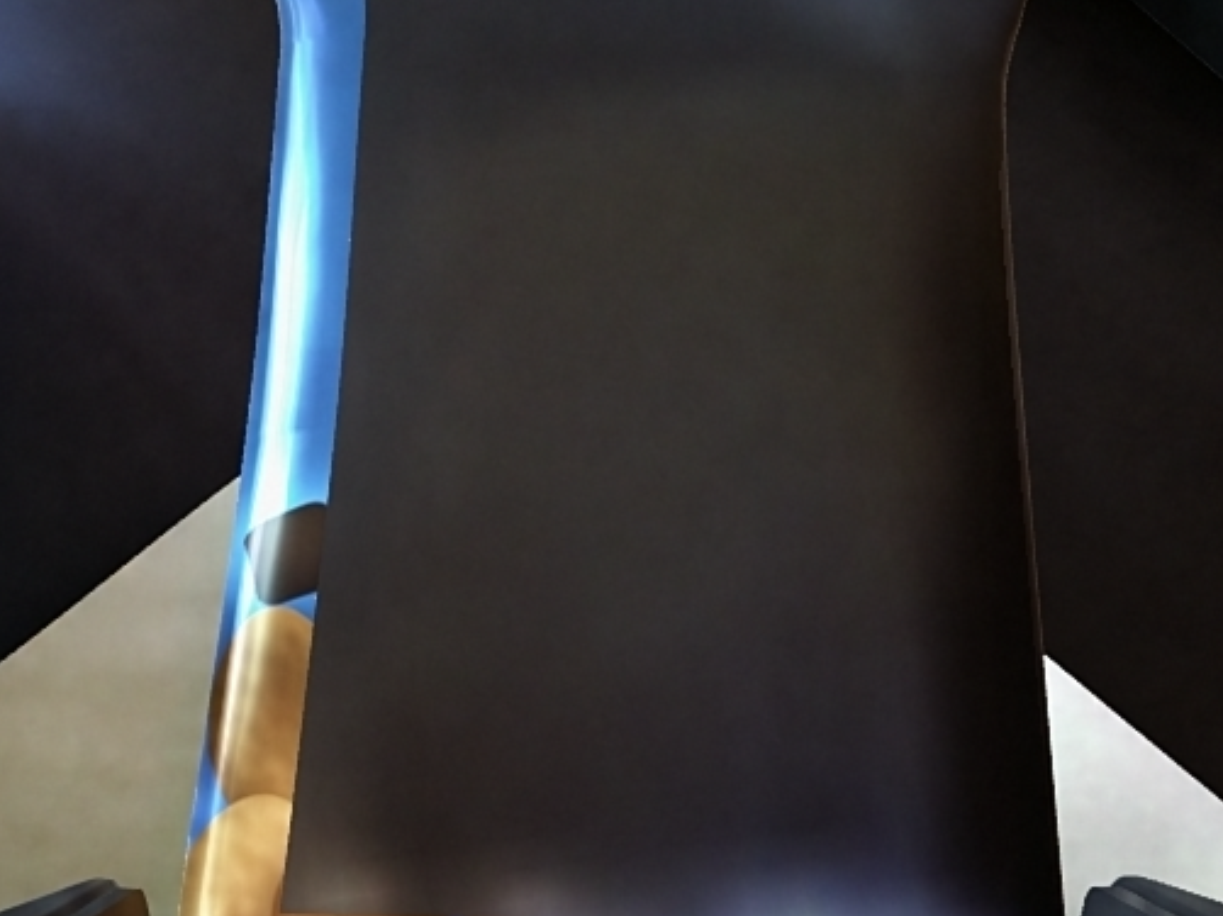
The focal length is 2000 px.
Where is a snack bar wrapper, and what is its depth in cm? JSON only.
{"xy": [612, 805], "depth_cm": 9.9}
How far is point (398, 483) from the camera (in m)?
0.106
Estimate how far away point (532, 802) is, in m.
0.099
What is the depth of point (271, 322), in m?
0.113
